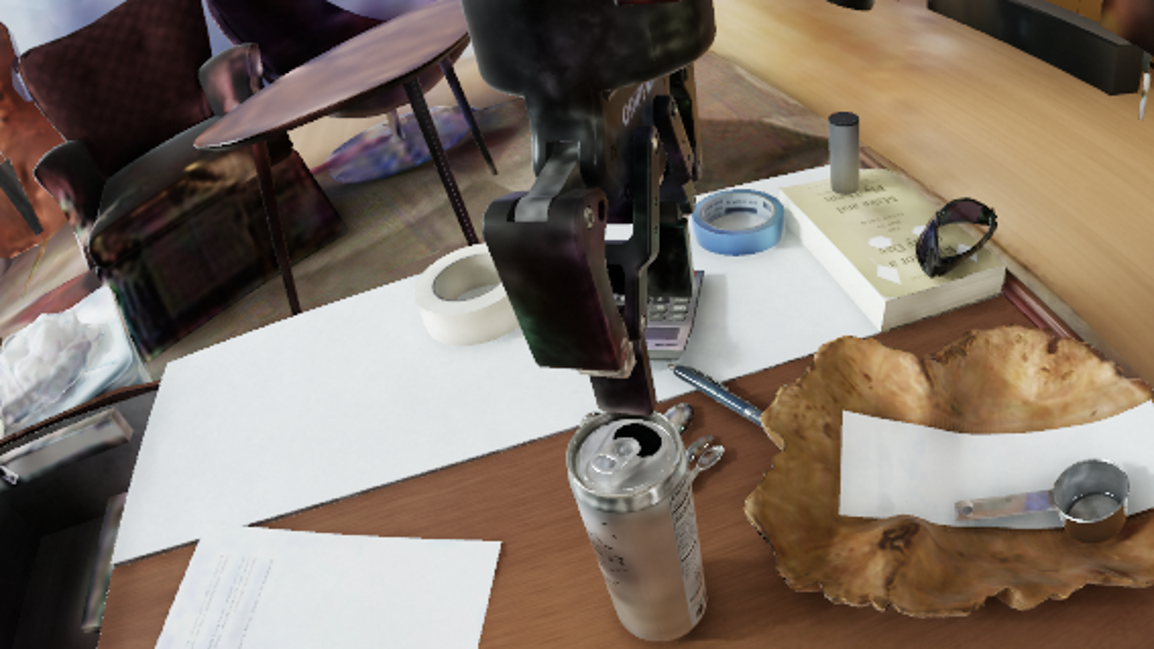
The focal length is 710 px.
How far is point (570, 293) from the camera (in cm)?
18.4
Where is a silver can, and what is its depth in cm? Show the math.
Position in the image: (642, 548)
Edges: (588, 532), (695, 517)
Apparent size = √((695 - 588)² + (532 - 517)²) = 108 px
Real size ≈ 5.4 cm
Distance from the camera = focal length × real size / apparent size = 710 × 5.4 / 108 = 35.5 cm
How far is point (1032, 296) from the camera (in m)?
0.568
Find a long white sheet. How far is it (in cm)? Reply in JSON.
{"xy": [326, 395], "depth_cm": 62.0}
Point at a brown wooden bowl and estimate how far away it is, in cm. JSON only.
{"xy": [906, 576], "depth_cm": 36.9}
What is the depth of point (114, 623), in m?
0.458
